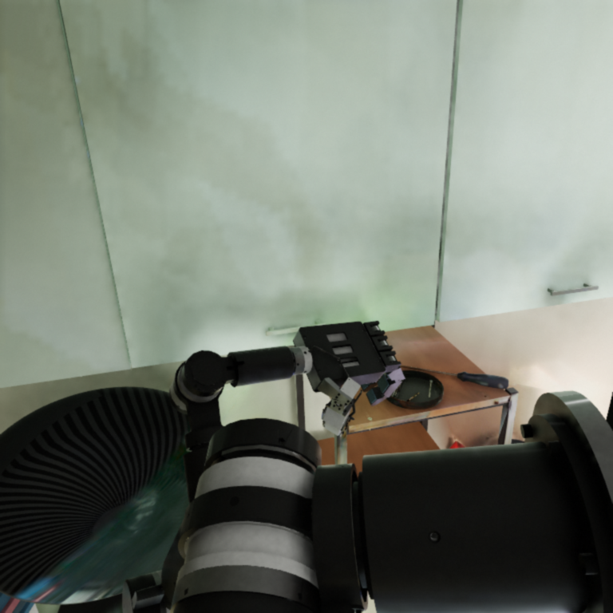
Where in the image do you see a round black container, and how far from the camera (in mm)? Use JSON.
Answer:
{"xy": [413, 382], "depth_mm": 1056}

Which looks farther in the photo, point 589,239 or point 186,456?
point 589,239

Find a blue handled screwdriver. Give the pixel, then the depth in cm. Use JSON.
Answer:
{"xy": [501, 385], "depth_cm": 101.4}

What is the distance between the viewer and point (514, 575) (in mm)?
287

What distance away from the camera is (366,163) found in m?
0.878

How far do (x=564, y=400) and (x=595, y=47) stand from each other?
2.825 feet

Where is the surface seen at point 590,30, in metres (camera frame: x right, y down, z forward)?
(0.500, -0.486, 0.888)

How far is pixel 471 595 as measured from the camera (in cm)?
29.3

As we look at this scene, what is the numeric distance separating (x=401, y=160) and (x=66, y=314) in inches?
25.10

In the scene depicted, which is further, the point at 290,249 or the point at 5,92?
the point at 290,249

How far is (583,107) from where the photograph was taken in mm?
940

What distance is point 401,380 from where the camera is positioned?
0.875 m

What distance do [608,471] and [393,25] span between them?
759mm

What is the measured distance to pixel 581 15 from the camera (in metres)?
0.874

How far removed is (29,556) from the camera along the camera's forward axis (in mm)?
898

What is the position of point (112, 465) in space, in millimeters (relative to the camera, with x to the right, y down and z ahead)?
(-346, 284, 896)

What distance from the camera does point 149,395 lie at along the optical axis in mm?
964

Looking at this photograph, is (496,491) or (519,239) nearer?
(496,491)

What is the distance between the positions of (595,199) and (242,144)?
723 millimetres
